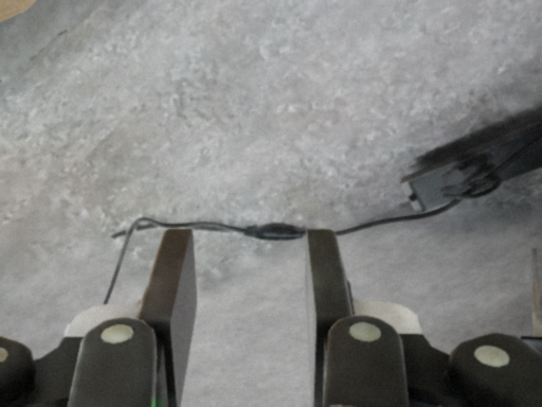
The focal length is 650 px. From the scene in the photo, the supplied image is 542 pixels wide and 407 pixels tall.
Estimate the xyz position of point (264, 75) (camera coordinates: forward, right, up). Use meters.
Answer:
(1.148, -0.012, 0.224)

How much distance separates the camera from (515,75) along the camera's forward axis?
1029mm

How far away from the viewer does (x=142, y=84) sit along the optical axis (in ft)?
4.024

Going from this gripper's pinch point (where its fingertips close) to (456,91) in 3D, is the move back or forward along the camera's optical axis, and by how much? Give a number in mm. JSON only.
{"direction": "forward", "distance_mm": 917}

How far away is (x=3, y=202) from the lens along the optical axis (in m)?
1.489

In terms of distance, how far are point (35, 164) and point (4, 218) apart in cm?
19.7

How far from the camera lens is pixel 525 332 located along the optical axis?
1.272 metres

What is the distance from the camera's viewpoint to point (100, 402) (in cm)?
9.0

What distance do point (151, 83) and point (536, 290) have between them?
2.854 ft

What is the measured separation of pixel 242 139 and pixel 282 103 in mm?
111

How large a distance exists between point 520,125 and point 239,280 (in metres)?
0.655

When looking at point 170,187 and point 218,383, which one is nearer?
point 170,187

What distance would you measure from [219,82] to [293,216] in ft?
0.984

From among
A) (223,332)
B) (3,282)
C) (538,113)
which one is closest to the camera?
(538,113)

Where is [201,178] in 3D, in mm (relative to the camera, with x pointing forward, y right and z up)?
(1300, -138, 50)

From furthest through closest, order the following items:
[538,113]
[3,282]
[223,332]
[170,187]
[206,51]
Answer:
[3,282]
[223,332]
[170,187]
[206,51]
[538,113]

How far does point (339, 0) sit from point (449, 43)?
0.188 meters

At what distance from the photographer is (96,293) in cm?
155.7

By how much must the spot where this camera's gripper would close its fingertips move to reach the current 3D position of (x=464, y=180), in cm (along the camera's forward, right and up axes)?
(87.3, 30.7, 5.0)

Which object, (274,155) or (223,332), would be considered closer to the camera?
(274,155)

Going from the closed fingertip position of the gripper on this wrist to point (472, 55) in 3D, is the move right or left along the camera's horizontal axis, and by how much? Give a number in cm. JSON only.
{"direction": "right", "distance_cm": 32.3}

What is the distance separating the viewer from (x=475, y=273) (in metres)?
1.235

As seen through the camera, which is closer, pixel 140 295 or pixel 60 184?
pixel 60 184

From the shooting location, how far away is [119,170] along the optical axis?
134.7cm

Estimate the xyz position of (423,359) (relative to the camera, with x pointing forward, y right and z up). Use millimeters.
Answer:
(107, 25, -26)

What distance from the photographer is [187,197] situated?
1.334 meters

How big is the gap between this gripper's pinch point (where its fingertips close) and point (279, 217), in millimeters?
1145
